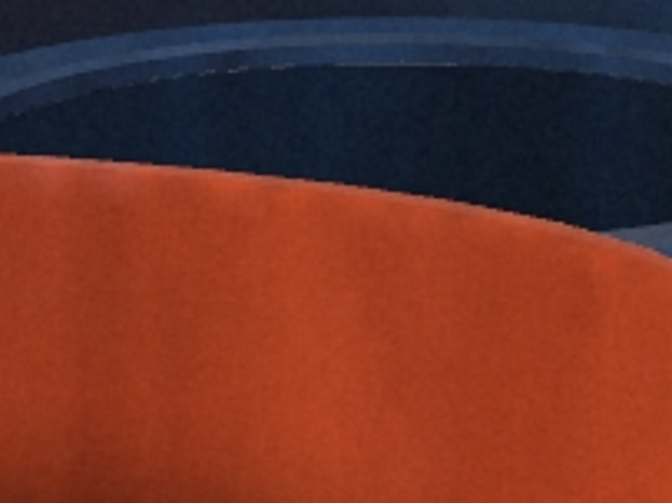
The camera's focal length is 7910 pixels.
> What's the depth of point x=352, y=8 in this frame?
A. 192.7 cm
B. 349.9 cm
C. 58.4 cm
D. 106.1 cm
C.
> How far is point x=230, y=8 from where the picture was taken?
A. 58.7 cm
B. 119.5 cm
A.
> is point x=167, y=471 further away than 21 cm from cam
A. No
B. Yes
B.
